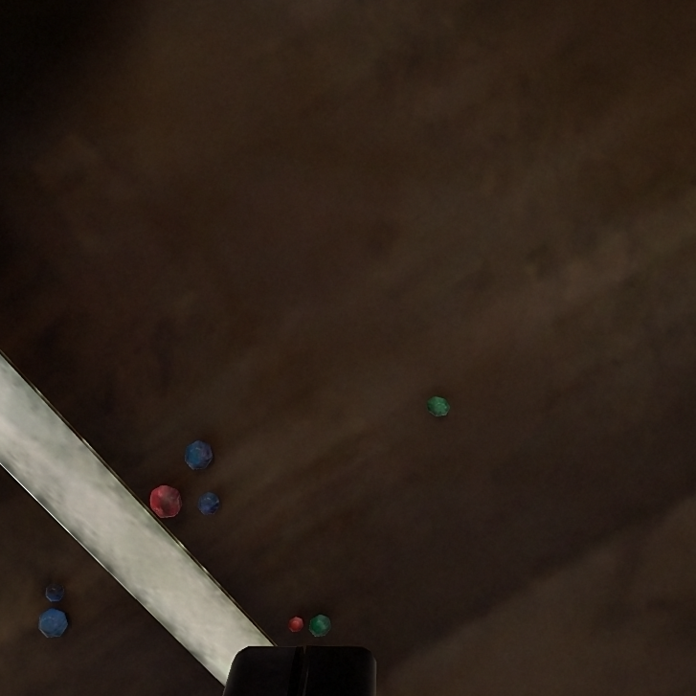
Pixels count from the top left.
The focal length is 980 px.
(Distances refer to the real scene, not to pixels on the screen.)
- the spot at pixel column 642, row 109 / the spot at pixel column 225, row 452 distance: 0.106 metres
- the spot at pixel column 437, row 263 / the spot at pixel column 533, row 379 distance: 0.031 metres
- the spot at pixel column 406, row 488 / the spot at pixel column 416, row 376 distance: 0.024 metres
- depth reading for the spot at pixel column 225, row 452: 0.202 metres
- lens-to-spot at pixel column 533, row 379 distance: 0.195 metres
